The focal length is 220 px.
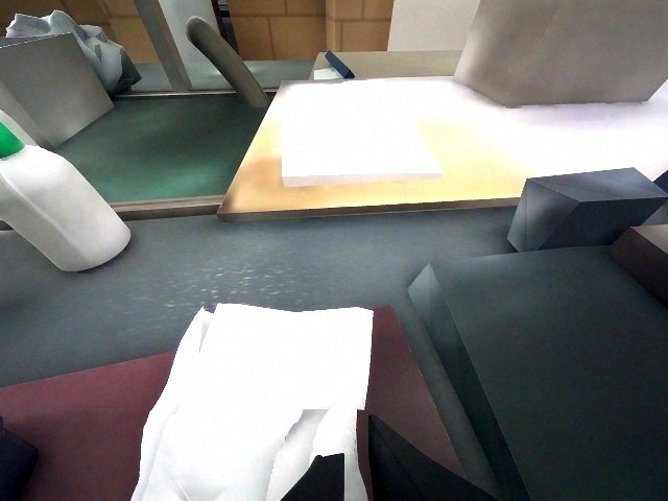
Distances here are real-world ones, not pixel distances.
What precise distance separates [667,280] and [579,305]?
0.061 metres

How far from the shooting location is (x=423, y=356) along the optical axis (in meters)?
0.159

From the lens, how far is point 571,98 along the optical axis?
1.435 ft

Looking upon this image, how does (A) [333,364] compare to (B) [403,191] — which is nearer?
(A) [333,364]

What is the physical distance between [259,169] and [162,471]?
289mm

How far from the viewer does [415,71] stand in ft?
2.174

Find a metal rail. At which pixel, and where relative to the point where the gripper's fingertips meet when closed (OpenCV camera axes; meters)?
(192, 204), offset (-0.166, -0.117, 0.175)

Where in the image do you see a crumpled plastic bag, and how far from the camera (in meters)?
(112, 65), 0.455 meters

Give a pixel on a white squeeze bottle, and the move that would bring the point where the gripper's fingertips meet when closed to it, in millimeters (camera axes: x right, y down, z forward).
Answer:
[58, 231], offset (-222, -79, 98)

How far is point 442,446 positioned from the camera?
0.112 m

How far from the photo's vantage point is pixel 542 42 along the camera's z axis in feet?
1.185

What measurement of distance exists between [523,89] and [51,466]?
2.299 feet

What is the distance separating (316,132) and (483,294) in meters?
0.317

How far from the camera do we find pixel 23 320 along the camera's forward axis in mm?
174

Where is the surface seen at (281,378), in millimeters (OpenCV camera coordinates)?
(-19, 46, 80)

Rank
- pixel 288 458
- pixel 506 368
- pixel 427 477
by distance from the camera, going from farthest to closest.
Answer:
pixel 506 368
pixel 288 458
pixel 427 477

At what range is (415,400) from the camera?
0.124 meters

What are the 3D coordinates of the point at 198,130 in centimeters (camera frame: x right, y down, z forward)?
(-24.4, -21.5, 40.4)

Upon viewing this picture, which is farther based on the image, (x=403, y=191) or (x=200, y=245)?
(x=403, y=191)

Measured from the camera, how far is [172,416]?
73 millimetres
